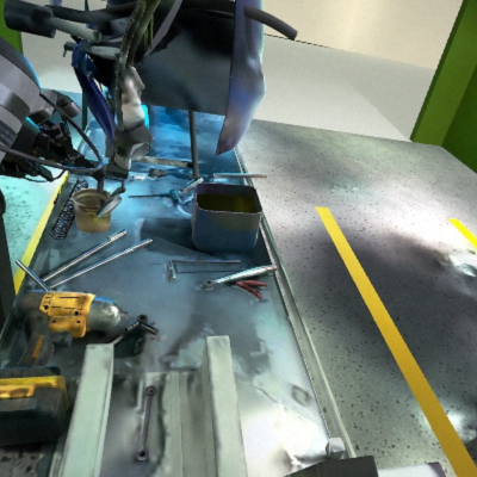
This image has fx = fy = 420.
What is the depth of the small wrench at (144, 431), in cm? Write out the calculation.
True size ≈ 12.7 cm
Edges: (141, 462), (151, 385)
Size in the image = sqrt((151 - 141)^2 + (462 - 385)^2) = 78 px
Depth = focal length * true size / size in the image = 420 * 12.7 / 78 = 68.4 cm
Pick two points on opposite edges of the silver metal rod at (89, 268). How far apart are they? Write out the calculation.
True size ≈ 25.7 cm
Edges: (49, 287), (151, 239)
Size in the image = sqrt((151 - 49)^2 + (287 - 239)^2) = 113 px
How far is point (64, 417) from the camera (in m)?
0.62
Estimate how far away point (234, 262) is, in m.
1.05
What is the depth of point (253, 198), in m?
1.16
